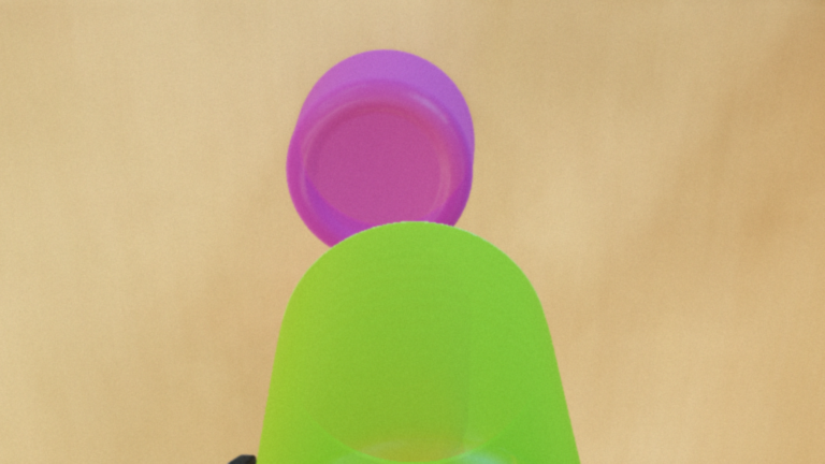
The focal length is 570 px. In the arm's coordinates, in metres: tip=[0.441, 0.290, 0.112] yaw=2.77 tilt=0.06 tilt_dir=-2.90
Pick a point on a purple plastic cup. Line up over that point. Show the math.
Purple plastic cup: at (367, 138)
Where the gripper would land: (407, 248)
Error right in the picture ≈ -0.014 m
Error up in the picture ≈ 0.058 m
Picture right, in the arm's axes = (cos(yaw), sin(yaw)) = (cos(2.77), sin(2.77)) = (-0.932, 0.363)
Picture up, in the arm's axes = (-sin(yaw), cos(yaw)) = (-0.363, -0.932)
Move = error right × picture right + error up × picture up = -0.014 × (-0.932, 0.363) + 0.058 × (-0.363, -0.932) = (-0.008, -0.059) m
Goal = tip + move = (0.441, 0.290) + (-0.008, -0.059) = (0.433, 0.231) m
Distance to move = √((-0.008)² + (-0.059)²) = 0.060 m
Lined up before the move (within 0.02 m)? 0.060 ≥ 0.02, so no
